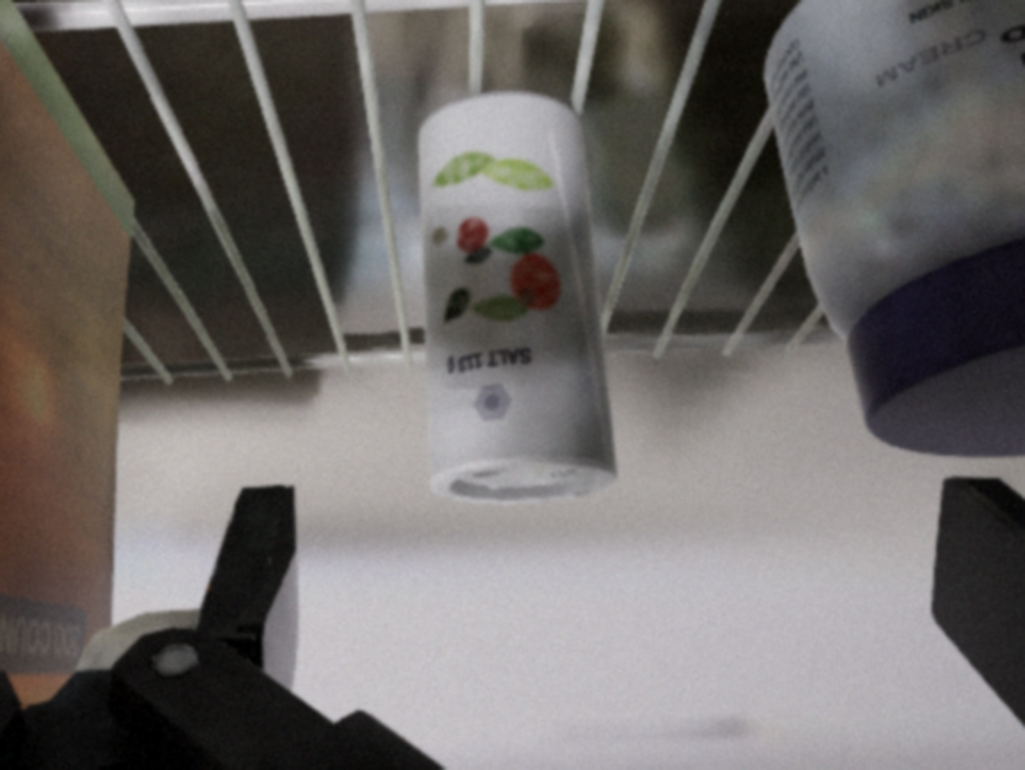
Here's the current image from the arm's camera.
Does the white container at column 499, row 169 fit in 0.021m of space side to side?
Nope
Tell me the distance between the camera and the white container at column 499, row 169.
Approximately 0.264m
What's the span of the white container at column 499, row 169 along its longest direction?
Approximately 0.095m
